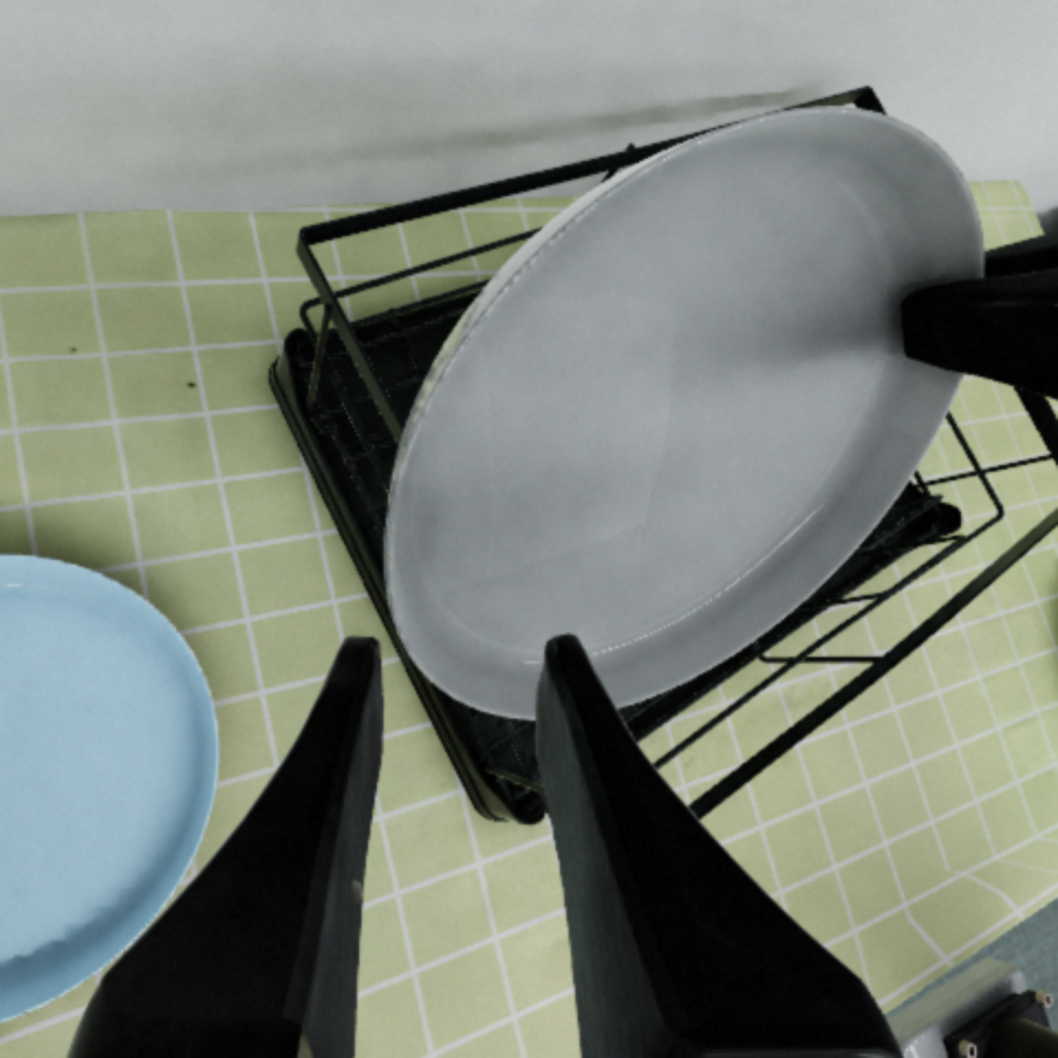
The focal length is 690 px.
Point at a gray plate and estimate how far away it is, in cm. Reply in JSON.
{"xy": [728, 461], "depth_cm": 21.8}
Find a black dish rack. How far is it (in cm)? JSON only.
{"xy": [1056, 430], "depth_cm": 42.4}
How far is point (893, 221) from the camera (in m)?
0.181
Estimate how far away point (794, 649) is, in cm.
47.8
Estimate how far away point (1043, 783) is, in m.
0.523
